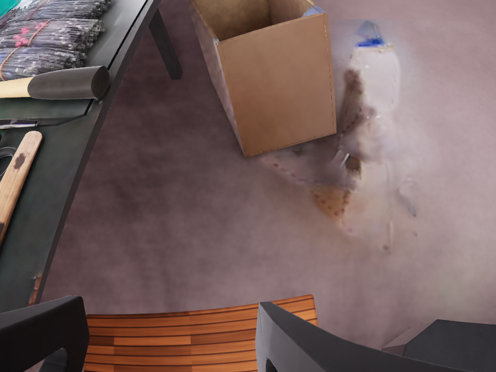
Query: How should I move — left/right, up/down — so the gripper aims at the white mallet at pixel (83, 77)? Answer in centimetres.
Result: 11.7 cm to the left, 8.2 cm up.
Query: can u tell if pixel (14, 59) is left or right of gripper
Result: Left.
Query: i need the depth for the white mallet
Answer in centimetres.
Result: 32.7 cm.
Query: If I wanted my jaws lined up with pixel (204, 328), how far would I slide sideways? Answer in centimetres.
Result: 0.8 cm to the right.
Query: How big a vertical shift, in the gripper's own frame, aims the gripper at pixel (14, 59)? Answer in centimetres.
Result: 12.1 cm up.
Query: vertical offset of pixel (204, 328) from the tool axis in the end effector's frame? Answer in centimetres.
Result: 27.6 cm down.
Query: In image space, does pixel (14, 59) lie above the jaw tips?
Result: Yes.
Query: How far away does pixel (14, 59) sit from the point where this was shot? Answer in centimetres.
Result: 40.0 cm.
